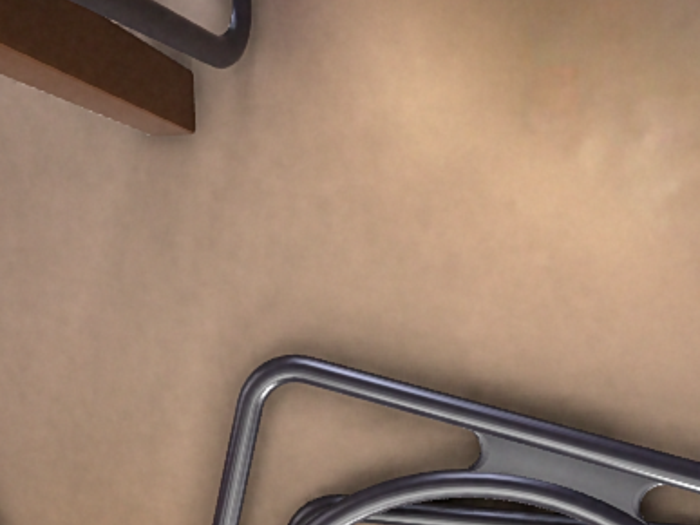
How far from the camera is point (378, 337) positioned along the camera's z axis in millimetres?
310

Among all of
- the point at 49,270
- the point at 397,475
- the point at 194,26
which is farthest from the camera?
the point at 49,270

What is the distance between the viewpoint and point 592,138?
0.287 meters

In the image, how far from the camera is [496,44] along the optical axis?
0.964ft

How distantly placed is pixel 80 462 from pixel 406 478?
19.0 centimetres

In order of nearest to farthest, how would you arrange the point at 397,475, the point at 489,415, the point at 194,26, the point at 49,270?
1. the point at 194,26
2. the point at 489,415
3. the point at 397,475
4. the point at 49,270

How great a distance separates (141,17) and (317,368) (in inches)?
6.62

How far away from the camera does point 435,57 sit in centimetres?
29.9

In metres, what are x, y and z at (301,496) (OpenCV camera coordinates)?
(-0.026, 0.126, 0.321)

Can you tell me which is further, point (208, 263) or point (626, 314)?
point (208, 263)

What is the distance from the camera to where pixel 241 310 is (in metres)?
0.323

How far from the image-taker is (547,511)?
29.8 cm

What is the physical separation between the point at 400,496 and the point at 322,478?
0.150 ft

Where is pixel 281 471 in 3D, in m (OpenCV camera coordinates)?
(-0.037, 0.112, 0.323)

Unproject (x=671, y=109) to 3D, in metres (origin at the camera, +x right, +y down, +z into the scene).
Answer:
(0.142, -0.066, 0.281)

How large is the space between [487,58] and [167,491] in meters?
0.280

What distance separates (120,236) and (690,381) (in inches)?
11.54

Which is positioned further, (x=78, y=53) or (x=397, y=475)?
(x=397, y=475)

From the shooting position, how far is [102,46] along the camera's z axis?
0.843 ft

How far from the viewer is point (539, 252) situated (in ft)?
0.963

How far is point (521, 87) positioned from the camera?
11.51 inches

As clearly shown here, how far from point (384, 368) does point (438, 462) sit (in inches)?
2.16

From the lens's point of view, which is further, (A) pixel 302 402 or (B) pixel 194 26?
(A) pixel 302 402
